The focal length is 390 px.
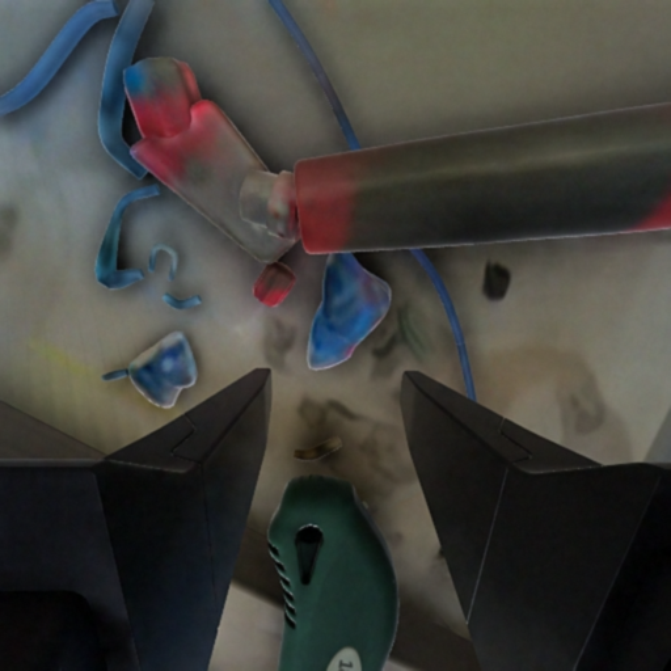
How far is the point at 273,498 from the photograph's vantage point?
15.8cm

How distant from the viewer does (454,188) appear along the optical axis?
3.84 inches

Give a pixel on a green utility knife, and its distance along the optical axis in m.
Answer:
[338,632], 0.122 m

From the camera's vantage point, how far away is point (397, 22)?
0.116 meters

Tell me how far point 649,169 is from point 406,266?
6.7 centimetres

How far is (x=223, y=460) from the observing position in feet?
0.220

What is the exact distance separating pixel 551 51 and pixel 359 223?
0.084m

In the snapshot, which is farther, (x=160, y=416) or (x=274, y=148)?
(x=160, y=416)

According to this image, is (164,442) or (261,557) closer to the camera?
(164,442)

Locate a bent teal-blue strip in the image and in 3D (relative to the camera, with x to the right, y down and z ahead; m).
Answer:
(104, 261), at (-0.073, -0.024, 0.125)

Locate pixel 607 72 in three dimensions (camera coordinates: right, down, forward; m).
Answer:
(0.084, -0.081, 0.121)

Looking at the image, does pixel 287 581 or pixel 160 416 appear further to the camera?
pixel 160 416

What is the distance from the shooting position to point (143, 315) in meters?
0.136

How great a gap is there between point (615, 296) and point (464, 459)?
109mm

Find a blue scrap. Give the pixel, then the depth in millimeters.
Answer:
[334, 341], 129 millimeters

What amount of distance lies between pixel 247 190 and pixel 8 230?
8.5 cm

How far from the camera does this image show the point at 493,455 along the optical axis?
64mm

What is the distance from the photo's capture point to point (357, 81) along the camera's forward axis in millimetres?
119

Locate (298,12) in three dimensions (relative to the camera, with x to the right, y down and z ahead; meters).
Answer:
(-0.011, -0.094, 0.114)

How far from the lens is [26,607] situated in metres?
0.037

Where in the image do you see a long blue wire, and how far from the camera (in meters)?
[299,36], 0.113 meters
